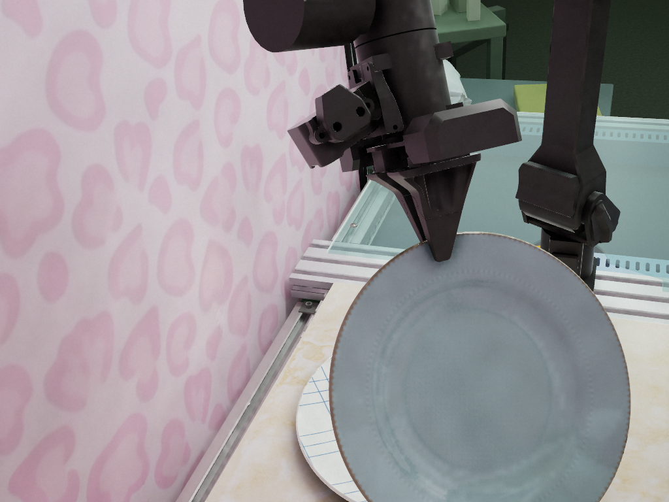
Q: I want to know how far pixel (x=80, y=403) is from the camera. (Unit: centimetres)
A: 60.8 centimeters
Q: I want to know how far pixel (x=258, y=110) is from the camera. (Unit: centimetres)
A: 85.3 centimeters
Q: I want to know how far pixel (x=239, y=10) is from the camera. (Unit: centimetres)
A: 79.0 centimeters
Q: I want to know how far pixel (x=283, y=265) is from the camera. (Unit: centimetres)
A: 95.6 centimeters
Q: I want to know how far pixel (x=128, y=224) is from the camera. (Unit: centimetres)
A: 64.7 centimeters
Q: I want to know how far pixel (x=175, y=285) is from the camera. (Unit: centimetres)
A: 72.7 centimeters
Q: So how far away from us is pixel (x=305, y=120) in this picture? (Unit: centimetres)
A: 52.6 centimeters
